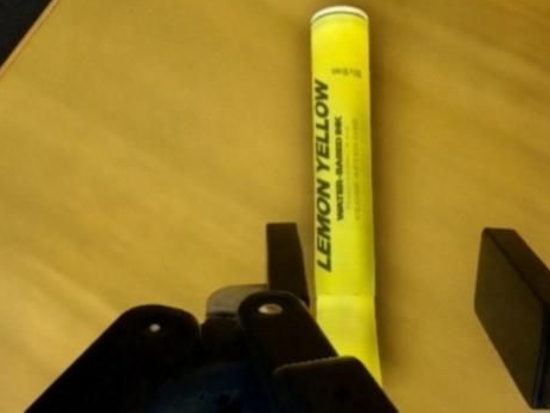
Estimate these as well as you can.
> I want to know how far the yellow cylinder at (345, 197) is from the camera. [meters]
Around 0.204m
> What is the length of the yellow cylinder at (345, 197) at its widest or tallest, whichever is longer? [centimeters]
Around 8.9cm
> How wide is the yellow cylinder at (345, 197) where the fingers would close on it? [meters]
Around 0.017m
